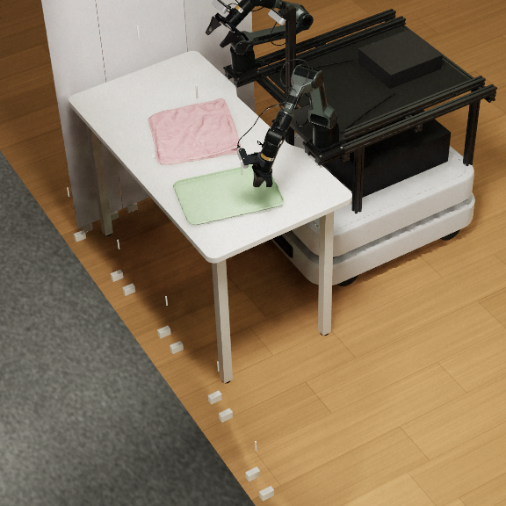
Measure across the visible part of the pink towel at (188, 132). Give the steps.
Actual span ≈ 33.0 cm
Edge pixels: (152, 138), (235, 125)
Apparent span = √((235 - 152)² + (138 - 125)²) = 84 px
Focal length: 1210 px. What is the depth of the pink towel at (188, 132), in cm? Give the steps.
Distance from the camera = focal length × actual span / apparent span = 1210 × 33.0 / 84 = 475.4 cm
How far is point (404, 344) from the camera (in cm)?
491.8
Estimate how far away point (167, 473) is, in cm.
451.9
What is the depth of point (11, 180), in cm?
584.7
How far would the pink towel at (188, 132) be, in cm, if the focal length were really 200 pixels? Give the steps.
Distance from the camera = focal length × actual span / apparent span = 200 × 33.0 / 84 = 78.6 cm
